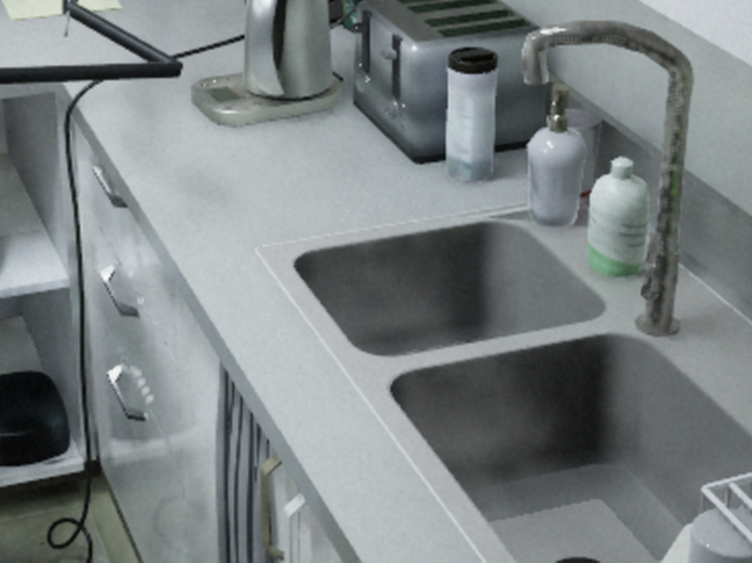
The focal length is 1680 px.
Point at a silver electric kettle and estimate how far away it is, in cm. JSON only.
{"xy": [274, 13], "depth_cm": 253.9}
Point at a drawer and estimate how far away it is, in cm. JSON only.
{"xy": [159, 531], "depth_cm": 275.9}
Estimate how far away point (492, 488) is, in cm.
202.7
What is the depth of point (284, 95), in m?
2.654
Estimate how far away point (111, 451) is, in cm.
308.6
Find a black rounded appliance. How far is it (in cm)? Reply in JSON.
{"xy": [33, 401], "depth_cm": 330.1}
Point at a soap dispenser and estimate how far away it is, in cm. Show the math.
Position in the image: (549, 183)
Edges: (557, 84), (557, 228)
Size in the image = 228 − 84 = 144 px
Real size ≈ 19.8 cm
Distance = focal length × real size ÷ size in the image = 1680 × 19.8 ÷ 144 = 231.0 cm
